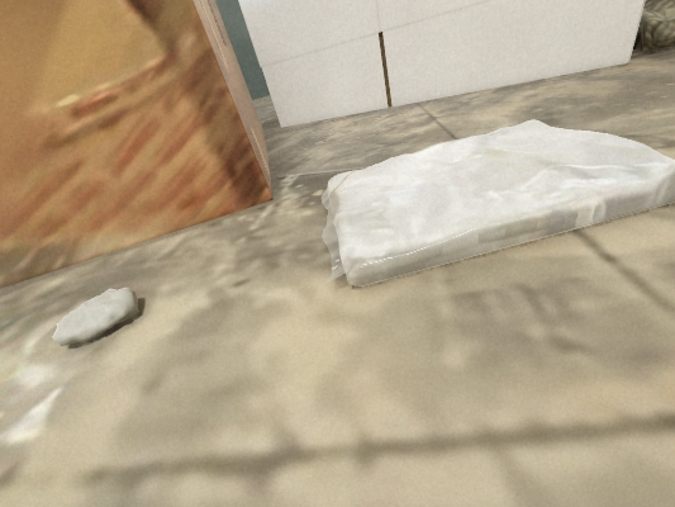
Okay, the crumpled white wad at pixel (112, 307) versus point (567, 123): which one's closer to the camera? The crumpled white wad at pixel (112, 307)
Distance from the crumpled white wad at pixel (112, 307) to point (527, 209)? 269 millimetres
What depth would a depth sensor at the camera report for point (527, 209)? 167 millimetres
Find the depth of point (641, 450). 88 millimetres
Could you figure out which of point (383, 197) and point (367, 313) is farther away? Point (383, 197)
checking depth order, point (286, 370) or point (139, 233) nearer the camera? Point (286, 370)
